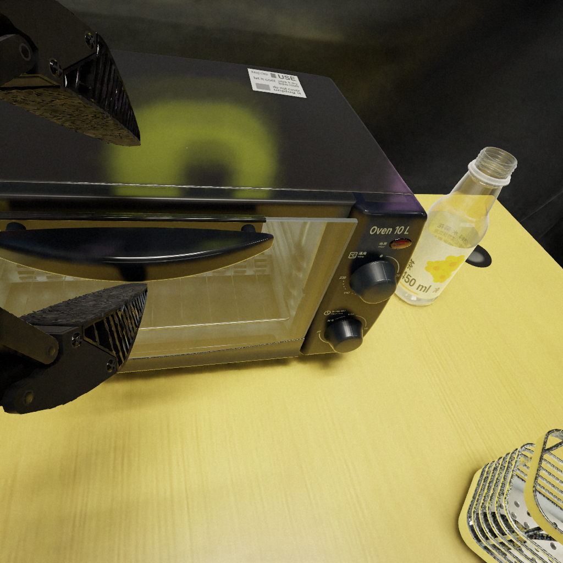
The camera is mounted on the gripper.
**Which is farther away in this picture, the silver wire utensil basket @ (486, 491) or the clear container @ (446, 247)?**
The clear container.

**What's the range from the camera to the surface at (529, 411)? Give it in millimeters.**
408 mm.

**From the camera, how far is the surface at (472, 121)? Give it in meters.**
0.747 m.

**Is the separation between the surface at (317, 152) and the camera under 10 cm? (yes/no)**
No.

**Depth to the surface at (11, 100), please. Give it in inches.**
4.9 in.

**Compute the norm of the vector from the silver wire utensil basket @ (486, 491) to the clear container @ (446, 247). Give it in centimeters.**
22.9 cm.

